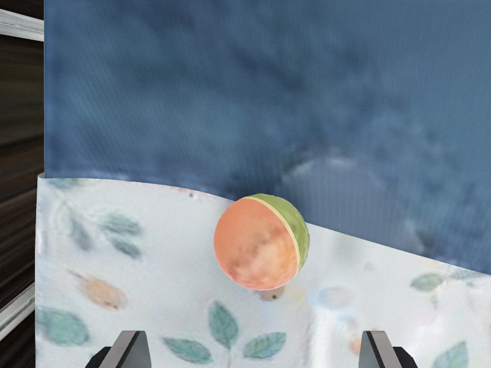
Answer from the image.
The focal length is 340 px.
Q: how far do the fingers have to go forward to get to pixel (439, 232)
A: Around 3.3 in
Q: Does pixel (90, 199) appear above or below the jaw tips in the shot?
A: Above
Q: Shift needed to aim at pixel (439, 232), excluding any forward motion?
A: Right: 4.1 in; up: 0.4 in
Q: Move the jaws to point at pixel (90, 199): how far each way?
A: Left: 3.8 in; up: 1.2 in
